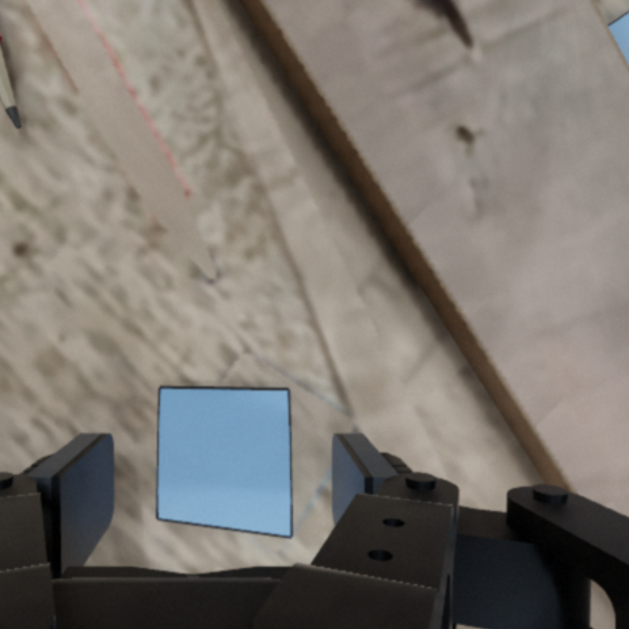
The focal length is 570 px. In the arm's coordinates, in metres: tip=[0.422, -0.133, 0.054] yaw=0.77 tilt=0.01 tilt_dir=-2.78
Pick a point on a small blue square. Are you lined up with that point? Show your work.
Small blue square: at (217, 430)
Going straight down, the gripper lands at: (226, 456)
Gap right in the picture ≈ -0.003 m
Gap up in the picture ≈ 0.007 m
Picture right, in the arm's axes = (cos(yaw), sin(yaw)) = (cos(0.77), sin(0.77)) = (0.718, 0.696)
Picture up, in the arm's axes = (-sin(yaw), cos(yaw)) = (-0.696, 0.718)
Move = gap right × picture right + gap up × picture up = -0.003 × (0.718, 0.696) + 0.007 × (-0.696, 0.718) = (-0.007, 0.003) m
New position = tip + move = (0.422, -0.133) + (-0.007, 0.003) = (0.415, -0.130) m
Distance to move = √((-0.007)² + 0.003²) = 0.008 m
Lined up (within 0.02 m)? 0.008 < 0.02, so yes
